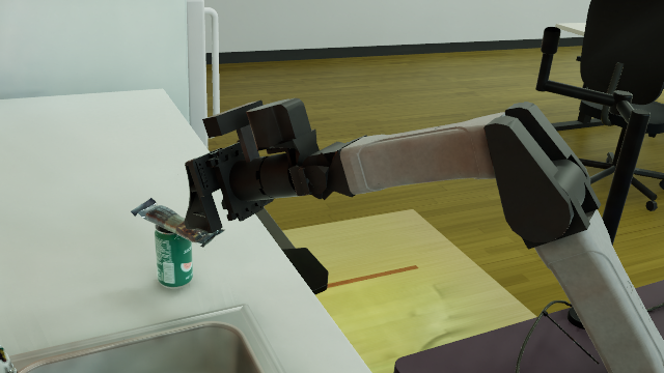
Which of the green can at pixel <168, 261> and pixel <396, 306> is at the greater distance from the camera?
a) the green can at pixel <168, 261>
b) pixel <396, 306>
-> b)
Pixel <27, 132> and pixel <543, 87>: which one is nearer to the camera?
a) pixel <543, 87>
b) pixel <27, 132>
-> a)
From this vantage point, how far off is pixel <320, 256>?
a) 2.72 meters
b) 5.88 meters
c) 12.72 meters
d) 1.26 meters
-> a)
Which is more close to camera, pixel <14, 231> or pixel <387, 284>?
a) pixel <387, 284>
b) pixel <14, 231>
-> b)
